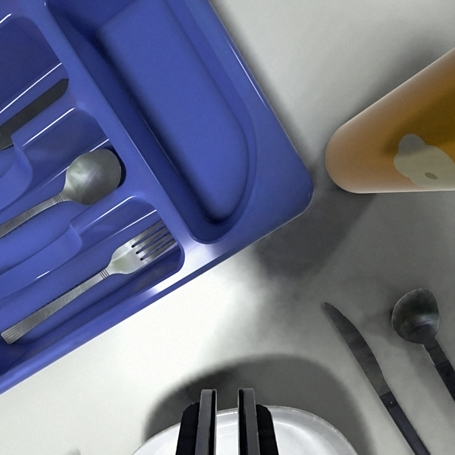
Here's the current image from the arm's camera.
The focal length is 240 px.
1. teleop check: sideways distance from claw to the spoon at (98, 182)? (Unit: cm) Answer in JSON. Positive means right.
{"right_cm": -10.9}
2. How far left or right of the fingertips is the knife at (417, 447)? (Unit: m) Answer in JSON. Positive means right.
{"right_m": 0.172}
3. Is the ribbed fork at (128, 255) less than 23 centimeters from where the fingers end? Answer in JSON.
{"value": true}
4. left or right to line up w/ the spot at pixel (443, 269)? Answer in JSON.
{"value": "right"}
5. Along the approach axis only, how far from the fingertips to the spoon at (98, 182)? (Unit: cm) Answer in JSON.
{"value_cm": 11.6}
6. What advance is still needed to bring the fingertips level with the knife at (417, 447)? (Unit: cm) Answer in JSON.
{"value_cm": 8.4}
